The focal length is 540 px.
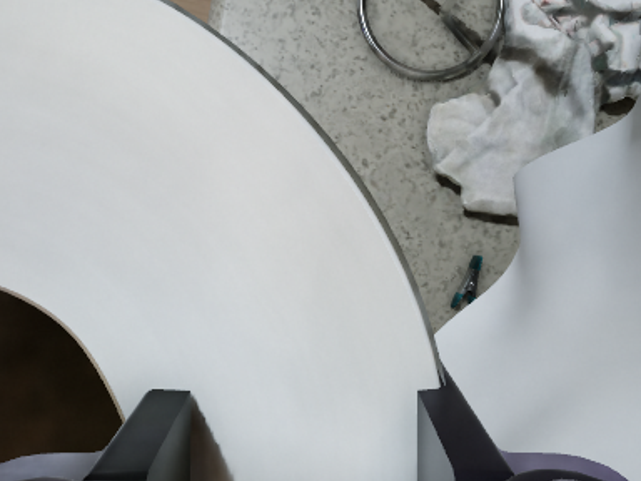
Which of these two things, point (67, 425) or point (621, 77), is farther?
point (621, 77)

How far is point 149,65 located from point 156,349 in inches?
1.34

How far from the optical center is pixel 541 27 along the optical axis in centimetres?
47.5

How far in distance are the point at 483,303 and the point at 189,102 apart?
0.988 feet

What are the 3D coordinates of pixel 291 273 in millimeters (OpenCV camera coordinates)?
(-4, 4, 66)

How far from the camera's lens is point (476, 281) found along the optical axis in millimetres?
502

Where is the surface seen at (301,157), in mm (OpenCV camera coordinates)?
(-2, -10, 66)

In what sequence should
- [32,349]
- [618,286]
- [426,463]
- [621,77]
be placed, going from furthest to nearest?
1. [621,77]
2. [618,286]
3. [32,349]
4. [426,463]

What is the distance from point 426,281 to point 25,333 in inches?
17.24

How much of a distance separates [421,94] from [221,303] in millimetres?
482

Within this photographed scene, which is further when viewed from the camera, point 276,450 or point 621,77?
point 621,77

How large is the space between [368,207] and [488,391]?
0.21 metres

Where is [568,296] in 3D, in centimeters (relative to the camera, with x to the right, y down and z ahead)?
(10.2, 2.4, 22.1)

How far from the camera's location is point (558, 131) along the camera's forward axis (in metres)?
0.48

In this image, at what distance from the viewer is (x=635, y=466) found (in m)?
0.13

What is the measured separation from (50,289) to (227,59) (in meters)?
0.04

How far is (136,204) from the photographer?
0.216ft

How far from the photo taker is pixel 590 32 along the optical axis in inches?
18.82

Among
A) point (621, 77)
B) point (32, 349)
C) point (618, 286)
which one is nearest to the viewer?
point (32, 349)

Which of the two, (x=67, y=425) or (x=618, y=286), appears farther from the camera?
(x=618, y=286)

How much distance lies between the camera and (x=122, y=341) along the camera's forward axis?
66mm

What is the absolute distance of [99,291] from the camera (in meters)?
0.07

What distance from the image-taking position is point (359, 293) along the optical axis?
6.7cm
